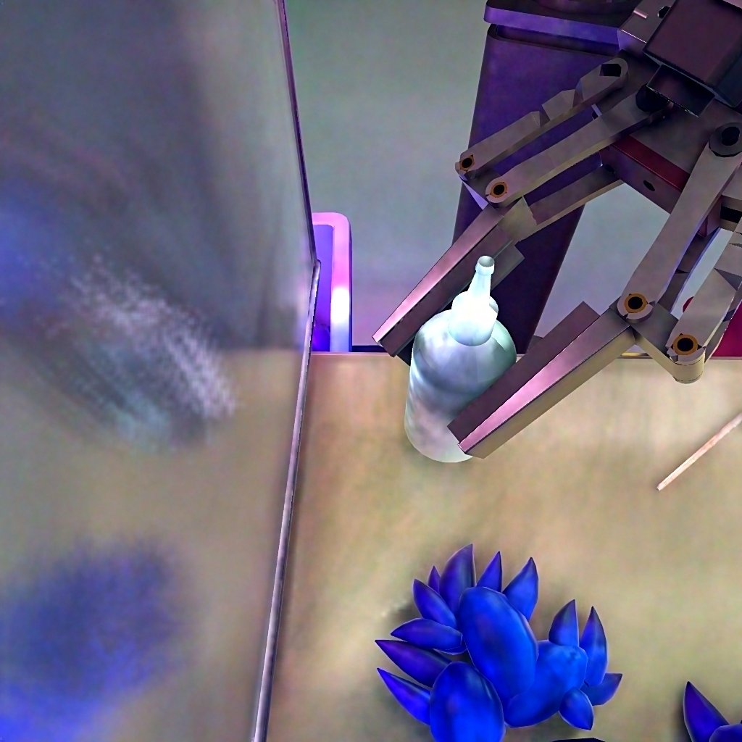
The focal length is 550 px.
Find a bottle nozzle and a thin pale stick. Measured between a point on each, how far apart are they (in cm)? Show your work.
Bottle nozzle: pixel (469, 324), depth ≈ 17.5 cm
Thin pale stick: pixel (688, 461), depth ≈ 26.1 cm
Gap across the image ≈ 13.3 cm
Depth gap = 26.1 - 17.5 = 8.6 cm
Distance = sqrt(gap across the image^2 + depth gap^2) = sqrt(13.3^2 + 8.6^2) = 15.8 cm
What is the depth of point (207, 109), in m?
0.12
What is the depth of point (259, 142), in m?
0.16
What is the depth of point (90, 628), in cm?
7.5
